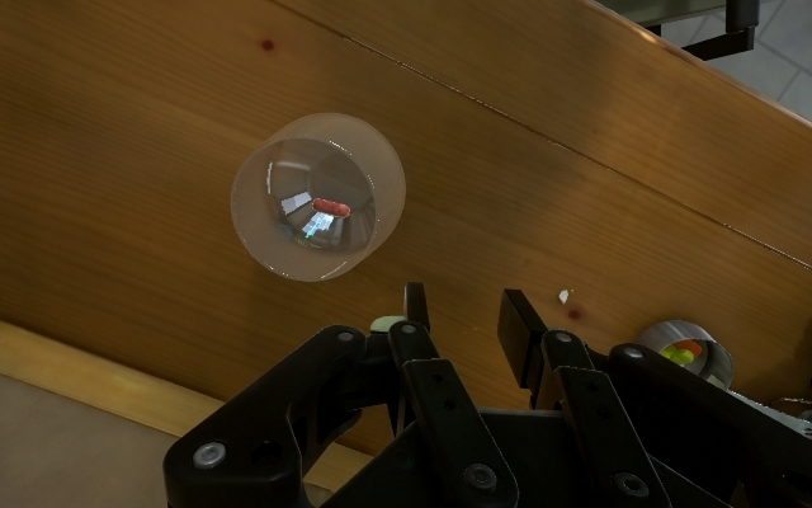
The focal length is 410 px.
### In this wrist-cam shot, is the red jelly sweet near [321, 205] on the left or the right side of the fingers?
left

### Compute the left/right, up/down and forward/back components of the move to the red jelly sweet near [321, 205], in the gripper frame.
left: 3.1 in, up: 0.7 in, forward: 4.8 in

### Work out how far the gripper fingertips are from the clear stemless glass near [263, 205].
5.8 in

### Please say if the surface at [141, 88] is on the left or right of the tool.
left

